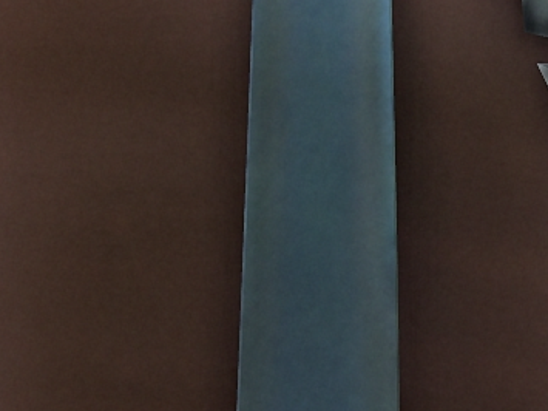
- how far away is the point at [269, 23] from the camera in this shot
I need it in inches. Digits only.
= 6.4
- How far off is the point at [294, 255] from whoever took this picture? I need it in inches. Digits only.
= 6.3
- Estimate the distance from the camera to the point at [383, 108]. I need it in inches. Digits only.
= 6.3
- Estimate how far from the lens the point at [345, 218] is. I need it in inches. Digits only.
= 6.3
